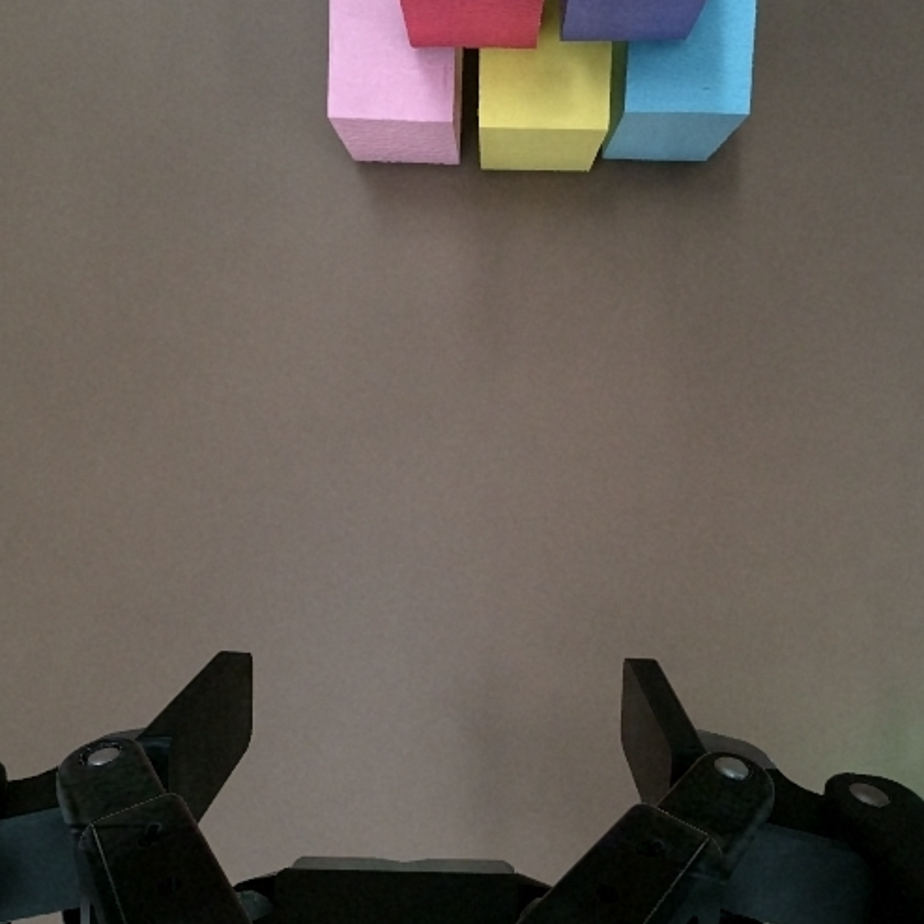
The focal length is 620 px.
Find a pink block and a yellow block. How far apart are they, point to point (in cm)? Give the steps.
Pink block: at (418, 100), depth ~ 29.4 cm
Yellow block: at (519, 116), depth ~ 29.4 cm
Offset in the image plane ~ 4.9 cm
Depth offset = 29.4 - 29.4 = 0.0 cm
Straight-line distance = sqrt(offset in the image plane**2 + depth offset**2) = sqrt(4.9**2 + 0.0**2) = 4.9 cm
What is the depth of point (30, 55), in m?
0.349
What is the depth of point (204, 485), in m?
0.374
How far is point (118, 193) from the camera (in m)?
0.357
